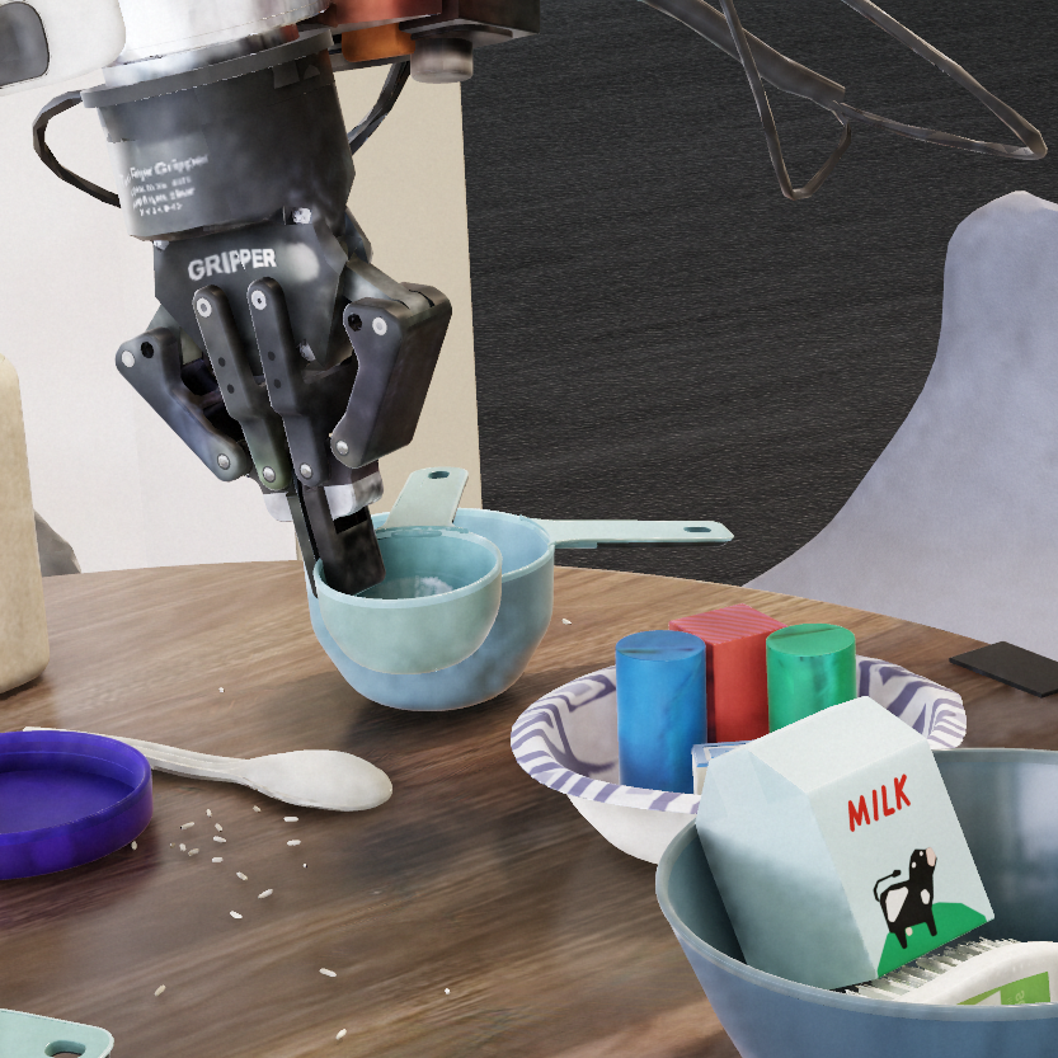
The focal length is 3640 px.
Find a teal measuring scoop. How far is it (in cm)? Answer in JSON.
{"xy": [424, 631], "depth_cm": 114.7}
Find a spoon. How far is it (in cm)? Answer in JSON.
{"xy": [290, 784], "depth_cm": 122.8}
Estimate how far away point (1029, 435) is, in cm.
300.7
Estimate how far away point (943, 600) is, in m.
2.99
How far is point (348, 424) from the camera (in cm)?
114.4
